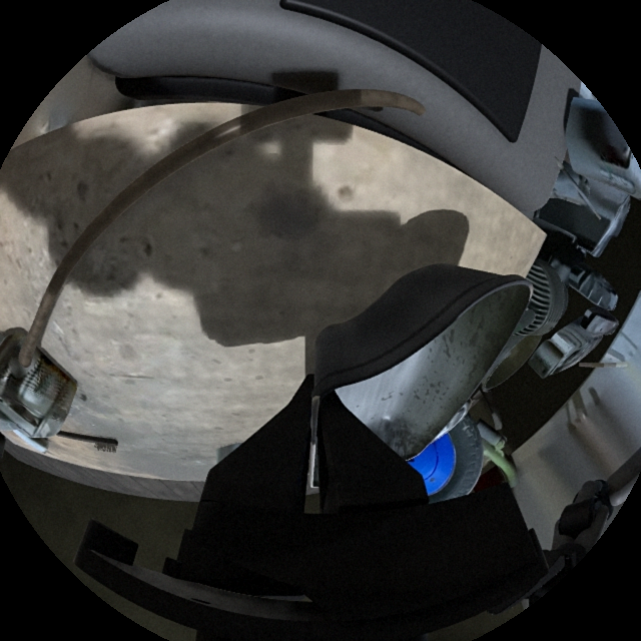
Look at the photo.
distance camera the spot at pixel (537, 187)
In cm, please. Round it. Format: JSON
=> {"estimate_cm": 16}
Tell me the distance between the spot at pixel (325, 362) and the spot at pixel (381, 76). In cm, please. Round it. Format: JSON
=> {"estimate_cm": 17}
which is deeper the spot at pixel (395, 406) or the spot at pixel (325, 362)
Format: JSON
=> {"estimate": "spot at pixel (395, 406)"}
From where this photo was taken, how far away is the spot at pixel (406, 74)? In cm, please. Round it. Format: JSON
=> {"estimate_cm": 9}
